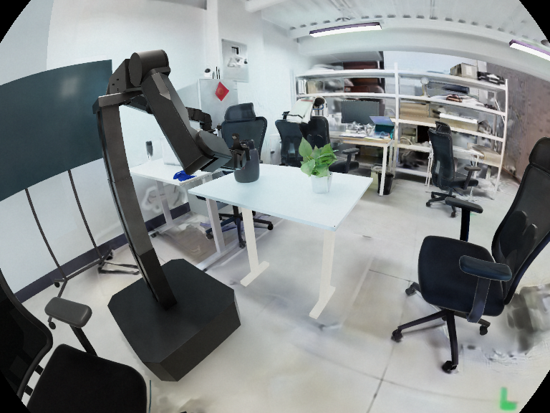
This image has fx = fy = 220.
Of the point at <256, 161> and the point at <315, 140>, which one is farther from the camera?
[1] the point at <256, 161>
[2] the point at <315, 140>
2
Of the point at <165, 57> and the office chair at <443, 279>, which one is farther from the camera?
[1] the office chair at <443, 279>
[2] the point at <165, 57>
1
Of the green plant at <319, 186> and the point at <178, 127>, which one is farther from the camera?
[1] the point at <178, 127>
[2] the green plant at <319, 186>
2
